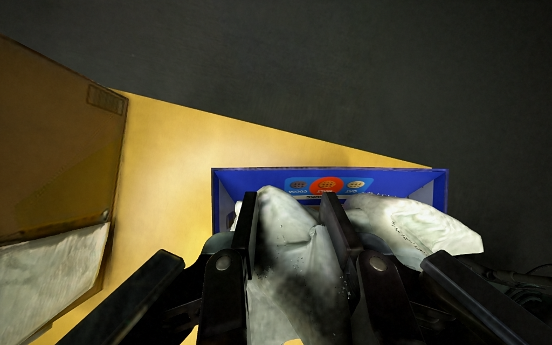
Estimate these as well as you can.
Estimate how far from the lens pixel (x=250, y=30) is. I need it in cm.

114.6 centimeters

Let me know how far beyond pixel (x=4, y=130) pixel (x=263, y=111) sits along the viewing direction. I need it in cm.

91.4 centimeters

ok so pixel (x=360, y=221) and pixel (x=300, y=94), which one is further away from the camera in this shot

pixel (x=300, y=94)

Tell me the distance from the viewpoint to pixel (x=288, y=72). I need it in cm.

114.5 centimeters

